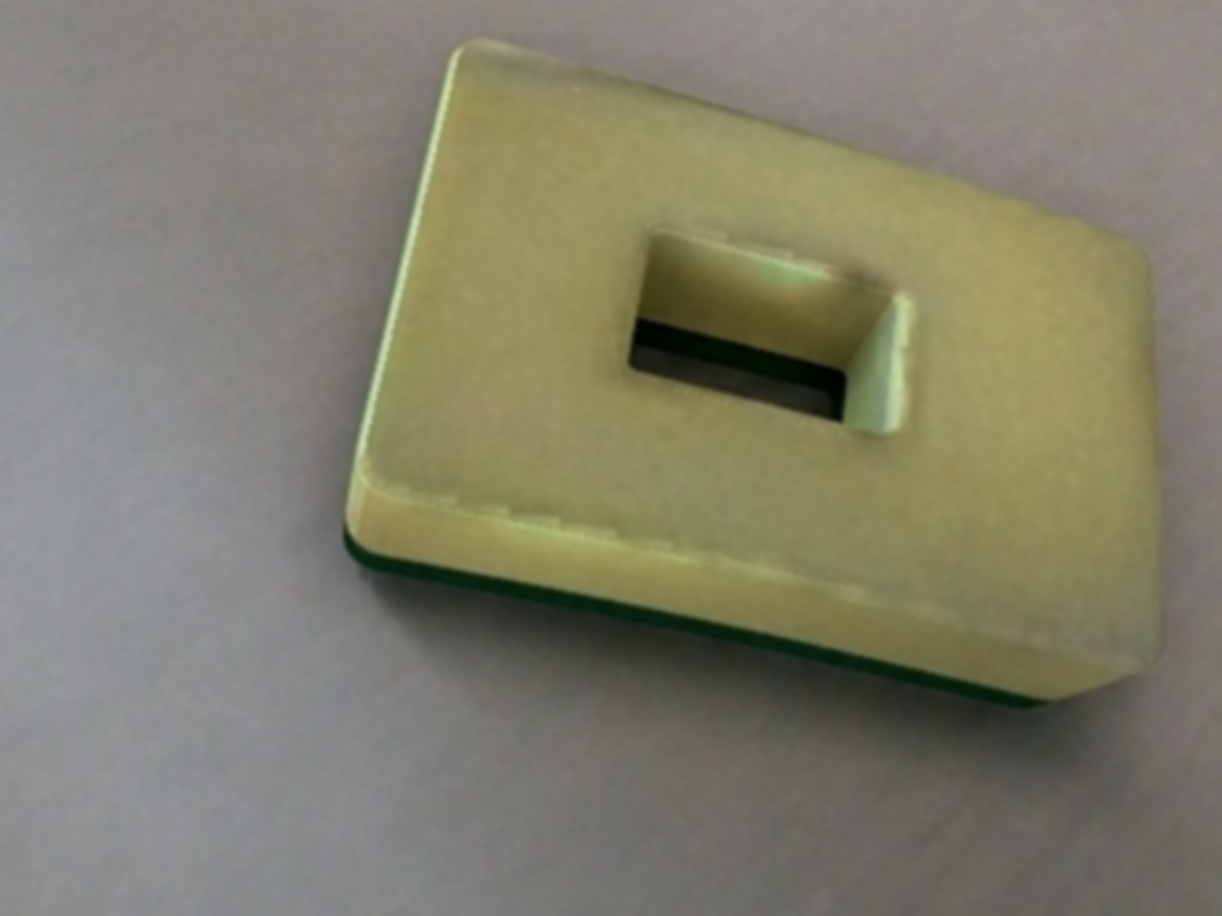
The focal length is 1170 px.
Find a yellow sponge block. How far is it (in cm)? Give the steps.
Location: (972, 570)
Edge pixels: (393, 296), (1158, 460)
Apparent span = sqrt((1158 - 393)^2 + (460 - 296)^2) = 782 px
Physical span: about 9.7 cm
Distance = focal length * physical span / apparent span = 1170 * 9.7 / 782 = 14.5 cm
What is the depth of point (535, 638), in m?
0.148
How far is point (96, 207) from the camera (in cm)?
16.0
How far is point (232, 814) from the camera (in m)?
0.131
